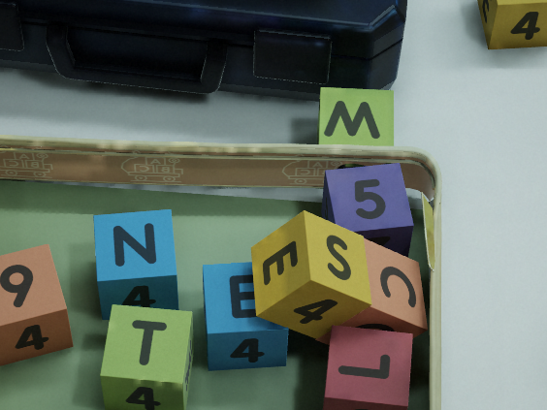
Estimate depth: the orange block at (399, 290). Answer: 0.940m
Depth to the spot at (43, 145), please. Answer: 1.004m
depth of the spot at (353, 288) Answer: 0.908m
